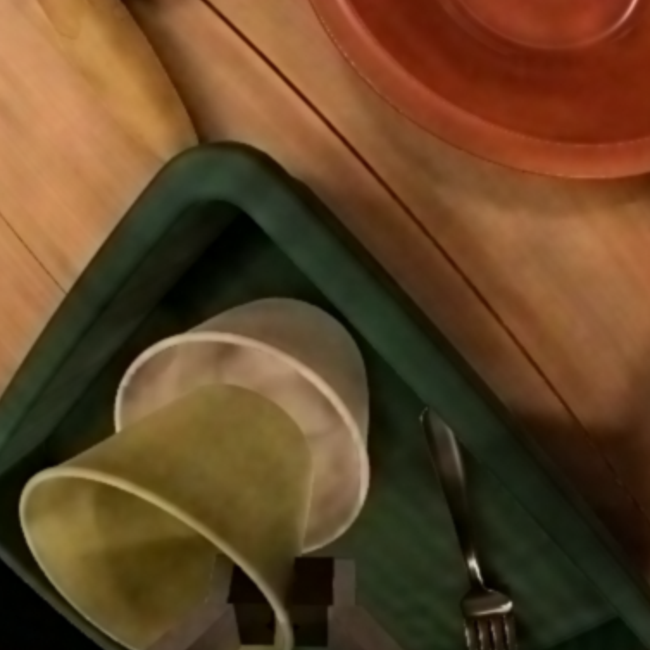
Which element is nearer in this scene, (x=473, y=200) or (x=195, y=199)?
(x=195, y=199)

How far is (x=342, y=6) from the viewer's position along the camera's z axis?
14.2 cm

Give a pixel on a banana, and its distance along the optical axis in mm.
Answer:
(92, 4), 175 mm

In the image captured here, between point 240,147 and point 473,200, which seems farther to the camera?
point 473,200

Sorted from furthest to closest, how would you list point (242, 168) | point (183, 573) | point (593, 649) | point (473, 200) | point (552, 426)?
point (593, 649), point (552, 426), point (473, 200), point (183, 573), point (242, 168)

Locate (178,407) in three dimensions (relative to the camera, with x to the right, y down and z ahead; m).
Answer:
(-0.041, 0.023, 0.149)

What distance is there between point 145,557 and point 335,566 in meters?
0.077

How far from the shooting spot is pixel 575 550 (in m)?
0.166

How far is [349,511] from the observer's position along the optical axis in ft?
0.588

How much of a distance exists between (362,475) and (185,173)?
107 mm

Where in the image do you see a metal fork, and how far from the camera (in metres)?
(449, 464), 0.239 metres

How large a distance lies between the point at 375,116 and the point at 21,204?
0.602 ft

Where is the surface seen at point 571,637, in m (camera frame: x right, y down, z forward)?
(0.149, 0.188, 0.270)

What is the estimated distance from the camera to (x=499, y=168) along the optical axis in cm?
19.4

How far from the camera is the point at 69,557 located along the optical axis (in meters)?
0.144

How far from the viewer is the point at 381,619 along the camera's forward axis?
29.6 cm

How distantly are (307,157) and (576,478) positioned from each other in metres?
0.190

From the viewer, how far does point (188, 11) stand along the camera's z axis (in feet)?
0.641

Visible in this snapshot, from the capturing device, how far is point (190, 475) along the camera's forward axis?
0.117 meters
